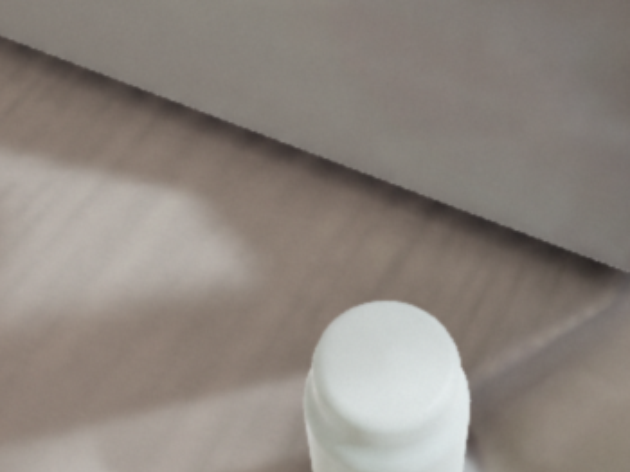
- the point at 431,190 or the point at 357,373 in front: The point at 357,373.
- the small white container near 416,399 observed depth: 22.1 cm.
- depth reading for the point at 416,328: 23.2 cm.
- closer one (the point at 620,71, the point at 108,71): The point at 620,71.
- depth to the point at 402,141: 32.3 cm.
